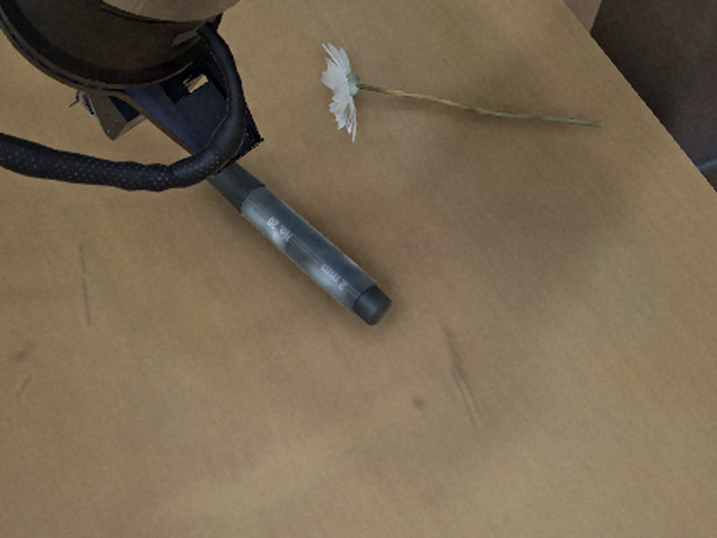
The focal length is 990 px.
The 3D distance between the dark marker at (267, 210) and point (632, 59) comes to 29.4 centimetres.
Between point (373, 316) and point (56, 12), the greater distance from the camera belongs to point (373, 316).
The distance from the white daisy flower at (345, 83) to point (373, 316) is 14.9 centimetres.
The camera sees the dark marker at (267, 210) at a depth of 53.2 centimetres.
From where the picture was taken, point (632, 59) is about 67.1 centimetres away.
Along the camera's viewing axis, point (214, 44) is 31.2 centimetres out.
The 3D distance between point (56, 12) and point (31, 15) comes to 1.9 centimetres.
